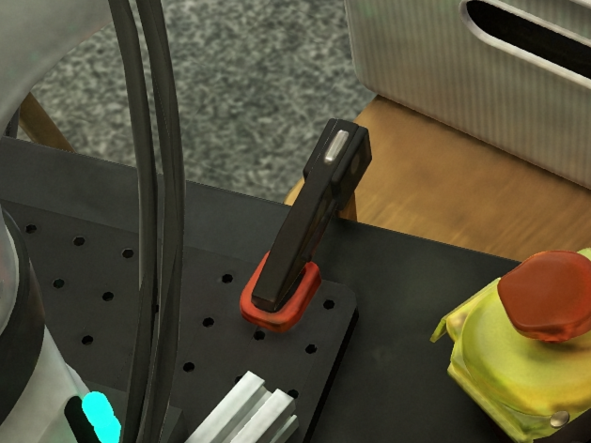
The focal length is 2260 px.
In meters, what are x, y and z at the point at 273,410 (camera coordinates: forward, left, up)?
(0.988, 0.009, -0.083)

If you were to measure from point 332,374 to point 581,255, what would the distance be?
14.2 cm

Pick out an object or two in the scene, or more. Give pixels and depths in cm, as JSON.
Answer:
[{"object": "yellow emergency stop button", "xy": [555, 389], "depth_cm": 94.8}, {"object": "clamp", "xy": [336, 168], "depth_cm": 105.6}]

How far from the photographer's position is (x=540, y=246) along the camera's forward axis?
119.8 cm

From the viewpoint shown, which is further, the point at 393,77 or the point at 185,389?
the point at 393,77

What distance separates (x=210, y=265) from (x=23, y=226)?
3.74 inches

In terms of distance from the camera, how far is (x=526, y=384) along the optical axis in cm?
95.2

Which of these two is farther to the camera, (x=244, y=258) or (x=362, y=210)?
(x=362, y=210)

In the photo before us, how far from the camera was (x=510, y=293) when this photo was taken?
94.6 centimetres

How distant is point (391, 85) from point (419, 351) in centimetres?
24.2

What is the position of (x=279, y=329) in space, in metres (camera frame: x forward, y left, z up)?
(1.039, 0.007, -0.050)

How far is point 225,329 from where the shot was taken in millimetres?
1043

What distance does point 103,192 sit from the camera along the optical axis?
3.638 ft

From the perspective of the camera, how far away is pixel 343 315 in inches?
41.08

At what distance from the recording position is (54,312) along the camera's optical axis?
1.055 meters

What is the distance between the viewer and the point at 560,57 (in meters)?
1.176

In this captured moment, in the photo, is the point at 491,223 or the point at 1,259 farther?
the point at 491,223

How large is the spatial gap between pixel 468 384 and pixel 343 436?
72 millimetres
